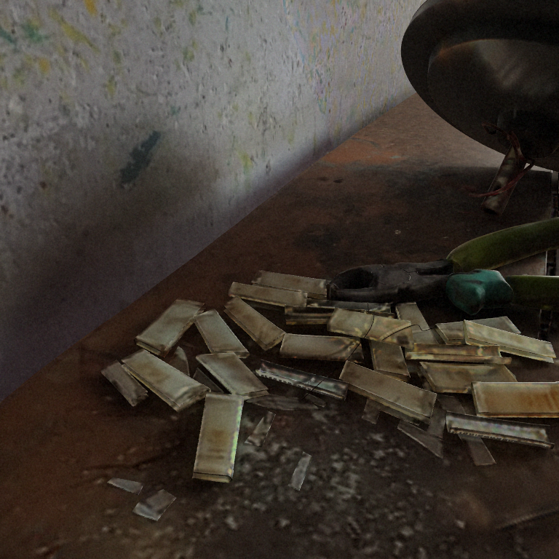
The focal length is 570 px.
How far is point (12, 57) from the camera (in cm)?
27.3
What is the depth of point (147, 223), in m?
0.392
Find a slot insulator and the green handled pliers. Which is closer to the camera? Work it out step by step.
Slot insulator: at (541, 402), depth ≈ 21.0 cm
Green handled pliers: at (392, 284), depth ≈ 27.7 cm
Comparison: 21.0 < 27.7
Answer: slot insulator
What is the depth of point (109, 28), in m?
0.324
